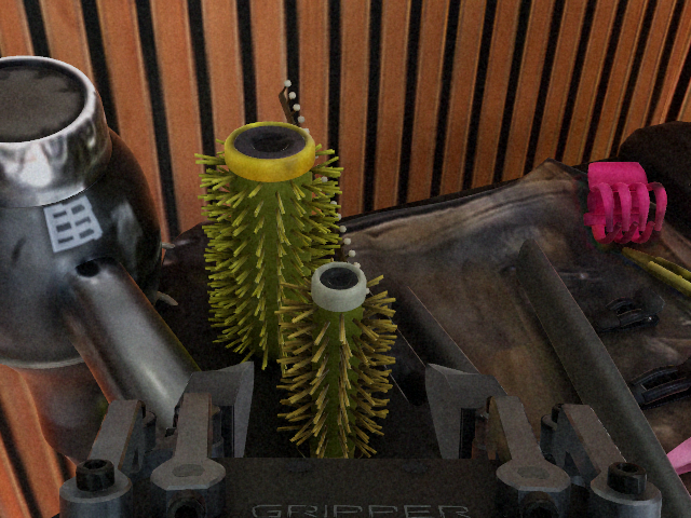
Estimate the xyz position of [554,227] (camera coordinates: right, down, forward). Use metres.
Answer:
(0.118, -0.018, 0.456)

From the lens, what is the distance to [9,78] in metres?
0.290

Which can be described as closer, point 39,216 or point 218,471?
point 218,471

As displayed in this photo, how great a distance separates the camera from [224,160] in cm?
29.3

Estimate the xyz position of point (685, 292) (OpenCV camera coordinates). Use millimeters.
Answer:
(178, 18, 426)

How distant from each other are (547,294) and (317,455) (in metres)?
0.152

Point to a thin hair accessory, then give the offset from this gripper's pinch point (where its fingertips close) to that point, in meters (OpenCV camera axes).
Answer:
(288, 83), offset (-0.023, -0.108, 0.122)

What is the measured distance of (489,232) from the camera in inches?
17.46

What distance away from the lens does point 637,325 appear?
1.318 feet

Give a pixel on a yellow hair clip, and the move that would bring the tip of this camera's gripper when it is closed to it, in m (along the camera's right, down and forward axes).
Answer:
(680, 277), offset (0.178, -0.021, 0.192)

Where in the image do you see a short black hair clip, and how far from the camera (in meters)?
(625, 316), 0.394 meters

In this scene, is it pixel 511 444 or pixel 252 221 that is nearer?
pixel 511 444

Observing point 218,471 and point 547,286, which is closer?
point 218,471

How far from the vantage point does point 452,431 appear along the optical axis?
7.25 inches

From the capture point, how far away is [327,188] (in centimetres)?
29.3

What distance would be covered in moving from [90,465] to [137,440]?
29 mm

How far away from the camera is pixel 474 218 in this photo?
0.444 meters

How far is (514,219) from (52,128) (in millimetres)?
261

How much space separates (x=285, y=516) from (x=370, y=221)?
1.025 feet

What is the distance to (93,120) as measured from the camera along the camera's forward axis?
11.16 inches

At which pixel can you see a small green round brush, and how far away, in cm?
(334, 350), 26.8 cm
